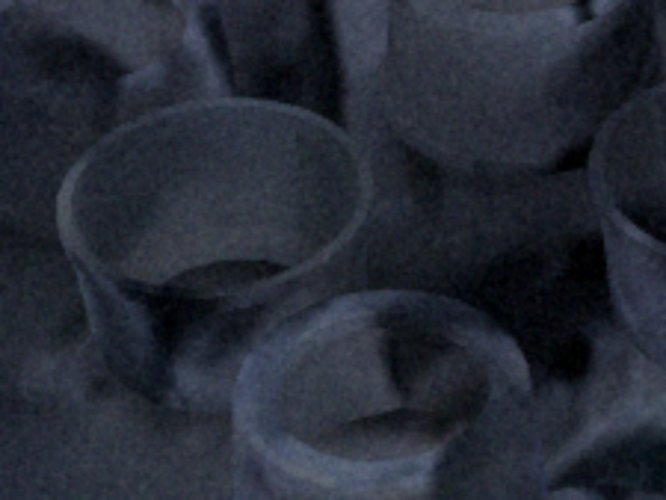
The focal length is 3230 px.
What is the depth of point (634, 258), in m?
0.513
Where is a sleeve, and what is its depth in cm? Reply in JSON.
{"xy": [338, 365], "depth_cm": 52.5}
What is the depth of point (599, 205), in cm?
51.5
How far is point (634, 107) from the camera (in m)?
0.535
